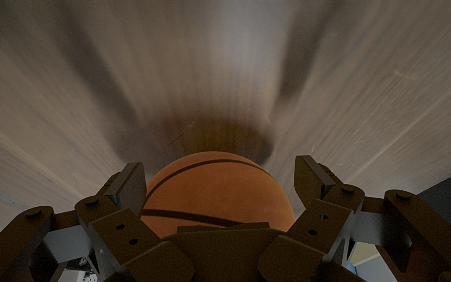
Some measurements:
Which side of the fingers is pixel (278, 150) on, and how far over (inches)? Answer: Right: 1.9 in.
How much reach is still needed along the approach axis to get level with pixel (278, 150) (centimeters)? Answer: 5.3 cm.
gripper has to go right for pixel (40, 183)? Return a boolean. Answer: False
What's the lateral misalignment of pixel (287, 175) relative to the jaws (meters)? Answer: Right: 0.067 m.
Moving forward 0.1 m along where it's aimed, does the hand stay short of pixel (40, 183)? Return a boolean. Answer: False
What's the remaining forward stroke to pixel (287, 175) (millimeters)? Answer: 85 mm.
